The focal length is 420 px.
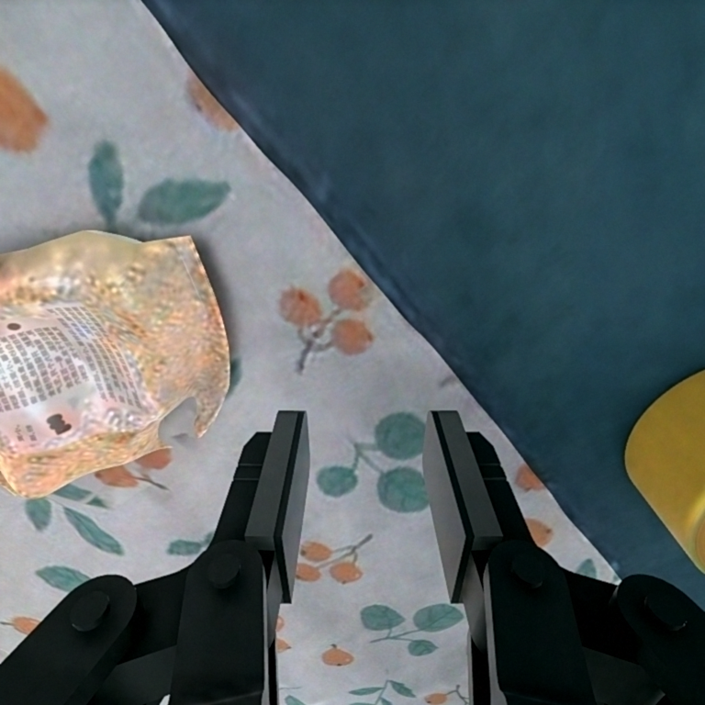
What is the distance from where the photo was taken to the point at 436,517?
0.323 feet

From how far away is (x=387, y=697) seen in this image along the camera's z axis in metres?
0.355

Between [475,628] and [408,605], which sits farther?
[408,605]

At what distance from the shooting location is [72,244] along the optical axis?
0.516 feet

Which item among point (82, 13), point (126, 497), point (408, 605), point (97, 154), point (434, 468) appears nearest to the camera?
point (434, 468)

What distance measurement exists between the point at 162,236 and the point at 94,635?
150 mm

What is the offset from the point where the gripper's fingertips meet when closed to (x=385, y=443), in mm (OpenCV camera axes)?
(14, 23, 119)

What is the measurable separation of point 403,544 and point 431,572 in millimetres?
31

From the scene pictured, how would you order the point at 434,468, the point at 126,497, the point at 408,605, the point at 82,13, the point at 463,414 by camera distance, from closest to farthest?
the point at 434,468
the point at 82,13
the point at 463,414
the point at 126,497
the point at 408,605

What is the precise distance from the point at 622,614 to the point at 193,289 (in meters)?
0.164

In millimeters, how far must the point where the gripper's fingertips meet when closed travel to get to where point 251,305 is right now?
107

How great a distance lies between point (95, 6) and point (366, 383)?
0.563 ft

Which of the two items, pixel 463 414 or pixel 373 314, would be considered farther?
pixel 463 414

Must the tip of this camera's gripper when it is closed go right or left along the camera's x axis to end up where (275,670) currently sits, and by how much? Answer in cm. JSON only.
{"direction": "left", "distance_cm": 1.7}

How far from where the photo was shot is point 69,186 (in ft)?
0.547

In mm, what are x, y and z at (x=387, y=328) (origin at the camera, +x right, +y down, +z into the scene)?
(16, -11, 190)

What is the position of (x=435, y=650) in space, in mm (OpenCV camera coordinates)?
(63, 225, 321)

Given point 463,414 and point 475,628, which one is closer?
point 475,628

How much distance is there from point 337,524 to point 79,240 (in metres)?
0.197

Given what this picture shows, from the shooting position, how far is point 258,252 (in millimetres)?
178

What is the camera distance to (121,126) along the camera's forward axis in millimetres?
155

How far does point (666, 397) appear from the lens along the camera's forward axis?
0.673 feet

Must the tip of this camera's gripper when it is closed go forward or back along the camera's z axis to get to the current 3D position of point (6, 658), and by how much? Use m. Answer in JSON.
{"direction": "back", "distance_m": 0.049}

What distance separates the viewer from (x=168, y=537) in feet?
0.858

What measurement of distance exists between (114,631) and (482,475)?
0.231ft

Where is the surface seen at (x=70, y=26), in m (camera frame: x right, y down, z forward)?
(-0.093, -0.108, 0.141)

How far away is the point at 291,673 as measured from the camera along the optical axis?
0.333 meters
